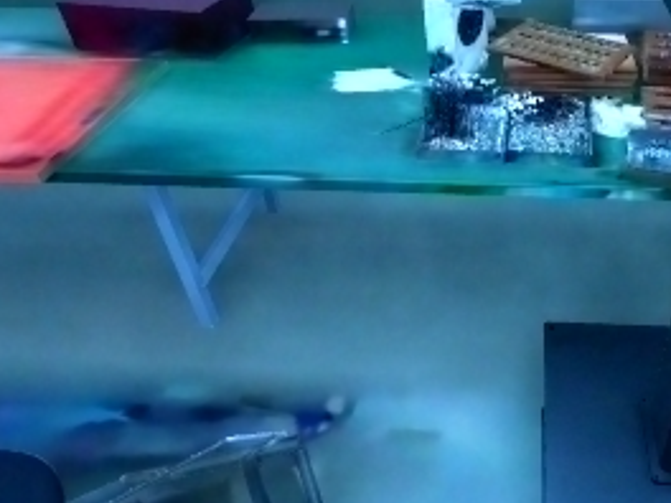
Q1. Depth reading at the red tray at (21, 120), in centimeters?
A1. About 147 cm.

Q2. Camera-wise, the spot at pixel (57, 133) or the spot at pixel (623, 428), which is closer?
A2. The spot at pixel (623, 428).

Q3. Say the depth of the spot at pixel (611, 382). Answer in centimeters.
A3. About 123 cm.

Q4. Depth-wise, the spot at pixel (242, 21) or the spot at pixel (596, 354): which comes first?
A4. The spot at pixel (596, 354).

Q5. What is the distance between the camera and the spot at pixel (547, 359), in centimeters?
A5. About 130 cm.

